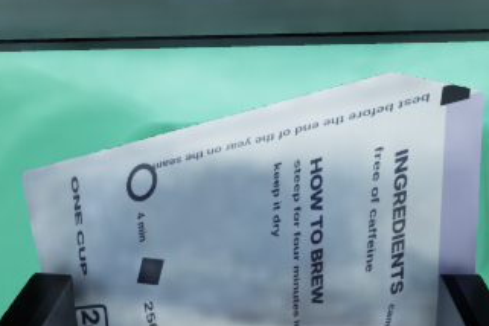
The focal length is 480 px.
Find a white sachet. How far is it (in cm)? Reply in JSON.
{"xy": [253, 220], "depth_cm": 8.3}
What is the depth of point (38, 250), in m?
0.085
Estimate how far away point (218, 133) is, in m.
0.081
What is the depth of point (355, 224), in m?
0.083
